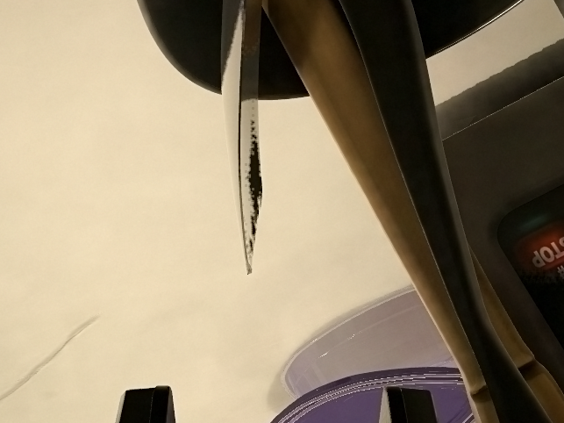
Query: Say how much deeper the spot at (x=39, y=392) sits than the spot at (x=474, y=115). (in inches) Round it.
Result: 3
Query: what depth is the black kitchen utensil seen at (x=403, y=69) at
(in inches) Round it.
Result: 8
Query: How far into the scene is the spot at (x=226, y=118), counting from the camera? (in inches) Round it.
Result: 6
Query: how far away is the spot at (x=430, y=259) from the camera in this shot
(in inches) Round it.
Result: 8
